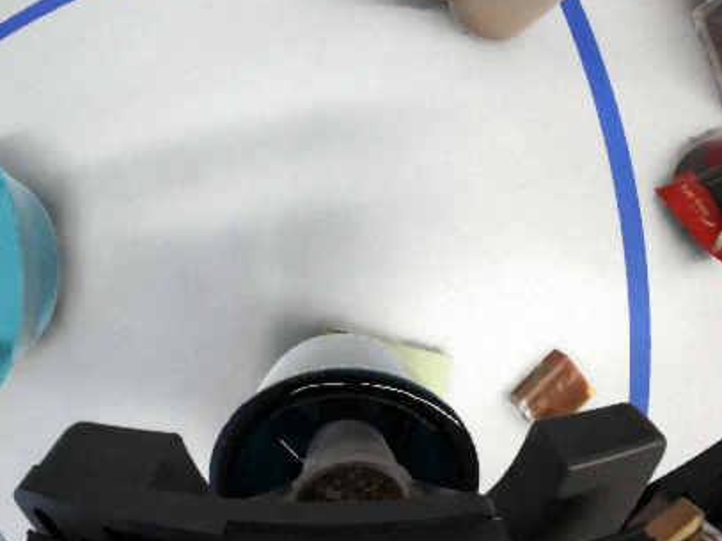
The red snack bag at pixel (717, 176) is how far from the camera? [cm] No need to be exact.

approx. 19 centimetres

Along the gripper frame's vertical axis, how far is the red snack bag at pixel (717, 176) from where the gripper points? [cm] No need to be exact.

up: 13 centimetres

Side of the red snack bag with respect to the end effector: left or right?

right

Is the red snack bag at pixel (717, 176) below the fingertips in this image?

no

